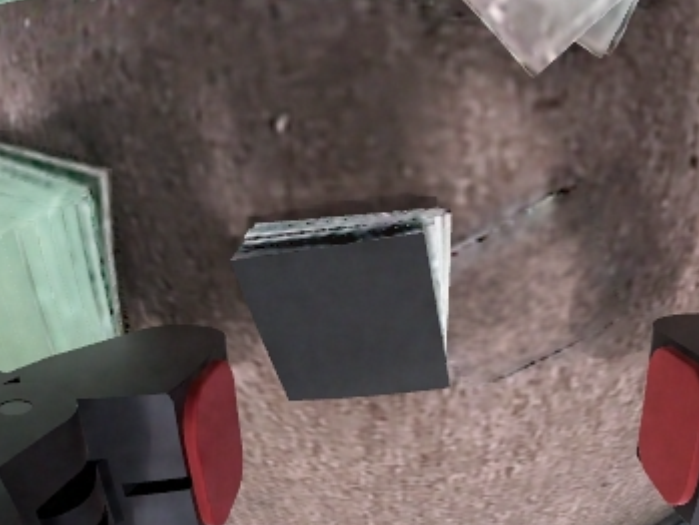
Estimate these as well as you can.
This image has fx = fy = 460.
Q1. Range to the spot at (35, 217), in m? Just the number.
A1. 0.09

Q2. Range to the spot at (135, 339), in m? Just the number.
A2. 0.10

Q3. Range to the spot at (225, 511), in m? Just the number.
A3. 0.09

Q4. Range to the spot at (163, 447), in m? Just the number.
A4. 0.07

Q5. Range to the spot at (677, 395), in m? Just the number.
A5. 0.08

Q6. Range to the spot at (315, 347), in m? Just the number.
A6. 0.12

